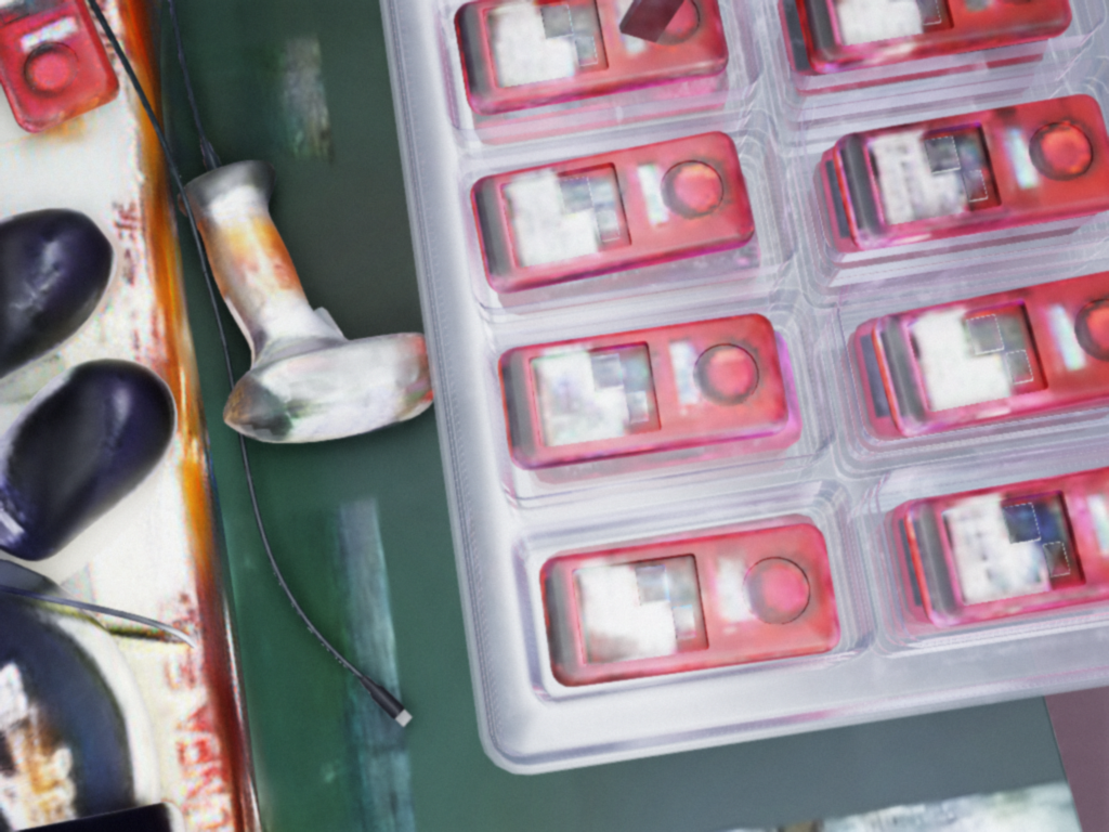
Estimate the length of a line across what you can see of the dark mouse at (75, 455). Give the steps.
True size ≈ 5.9 cm
Opposite edges: (31, 399), (115, 506)
Size in pixels = √((115 - 31)² + (506 - 399)²) = 136 px
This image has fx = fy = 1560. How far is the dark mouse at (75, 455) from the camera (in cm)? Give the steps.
Distance = focal length × true size / size in pixels = 1560 × 5.9 / 136 = 67.7 cm
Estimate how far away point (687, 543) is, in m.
0.614
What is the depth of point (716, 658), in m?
0.602
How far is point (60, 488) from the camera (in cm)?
67.2
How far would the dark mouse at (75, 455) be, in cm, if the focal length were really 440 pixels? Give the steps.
Distance = focal length × true size / size in pixels = 440 × 5.9 / 136 = 19.1 cm
